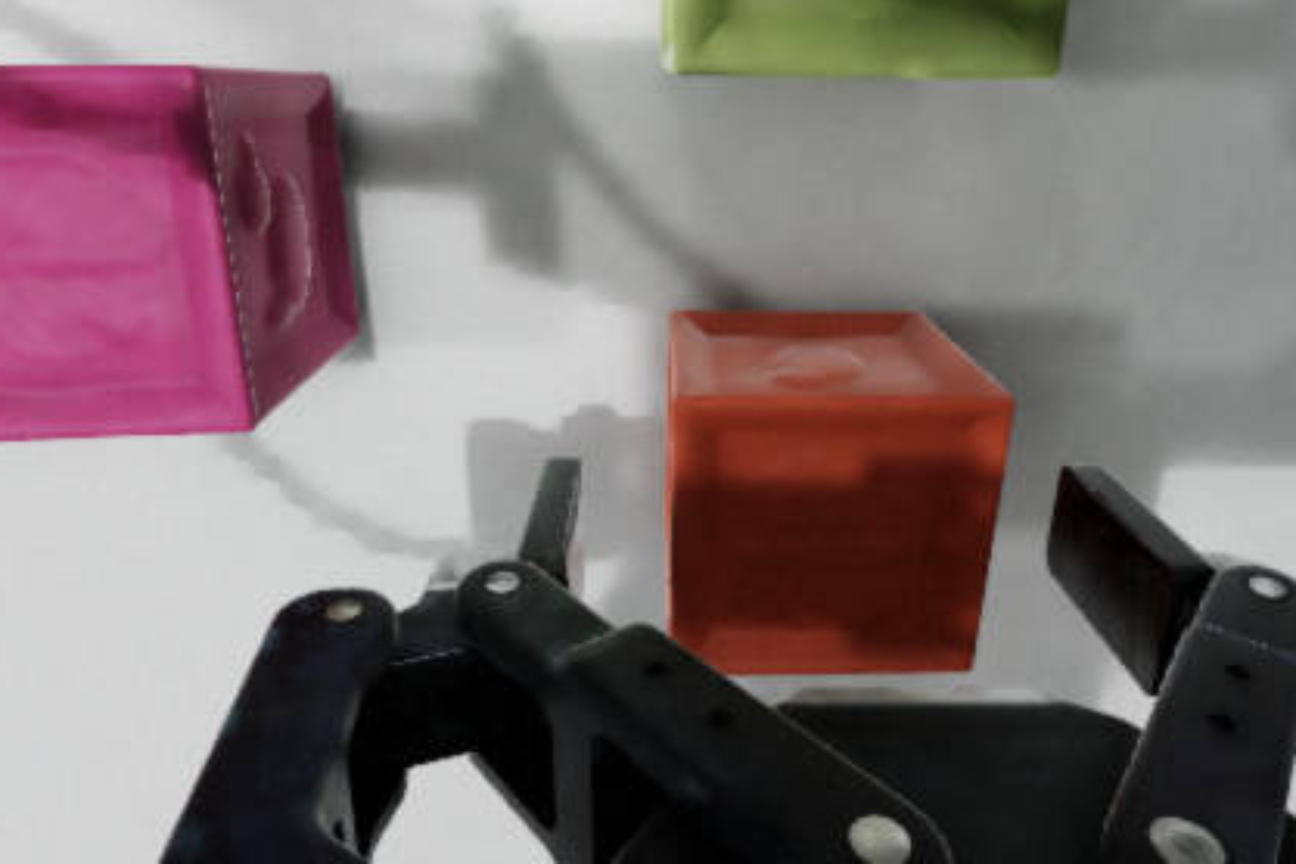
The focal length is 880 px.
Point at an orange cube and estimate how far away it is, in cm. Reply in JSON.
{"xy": [846, 548], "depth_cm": 14.7}
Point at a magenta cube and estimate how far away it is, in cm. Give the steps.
Location: (4, 181)
Edges: (121, 66), (121, 438)
Span in the image = 438 - 66 = 372 px
Real span ~ 5.4 cm
Distance from the camera = focal length * real span / span in the image = 880 * 5.4 / 372 = 12.8 cm
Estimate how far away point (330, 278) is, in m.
0.175
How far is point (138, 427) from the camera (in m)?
0.134
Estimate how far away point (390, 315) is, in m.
0.186
